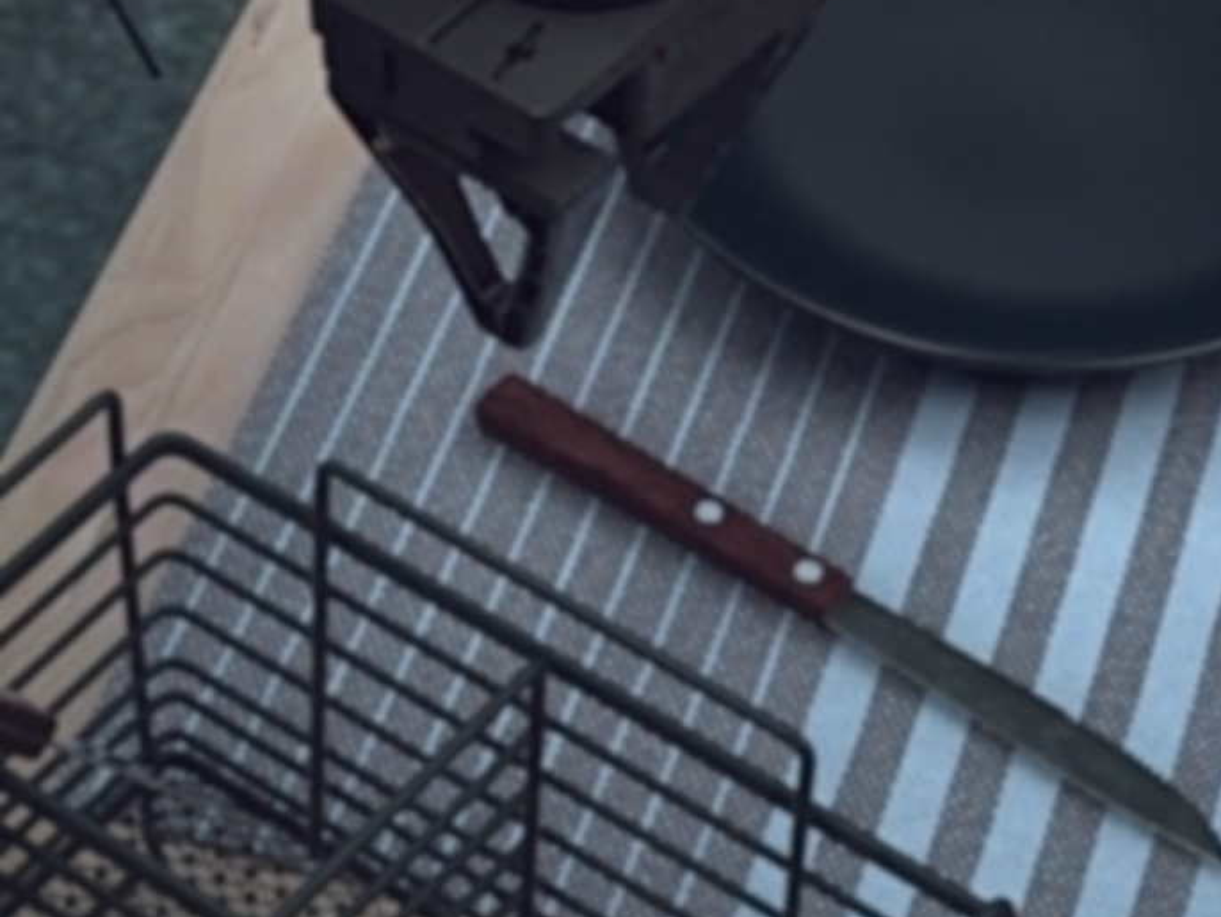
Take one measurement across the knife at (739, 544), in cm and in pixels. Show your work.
Real span ≈ 19.4 cm
Edge pixels: (484, 393), (1211, 823)
Span in the image = √((1211 - 484)² + (823 - 393)²) = 845 px
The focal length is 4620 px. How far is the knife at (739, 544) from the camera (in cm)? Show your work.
Depth = focal length × real span / span in the image = 4620 × 19.4 / 845 = 106.1 cm
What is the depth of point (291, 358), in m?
1.072
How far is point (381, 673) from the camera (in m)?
0.887
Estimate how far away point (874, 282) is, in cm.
108.3
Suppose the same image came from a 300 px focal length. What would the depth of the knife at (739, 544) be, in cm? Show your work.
Depth = focal length × real span / span in the image = 300 × 19.4 / 845 = 6.9 cm
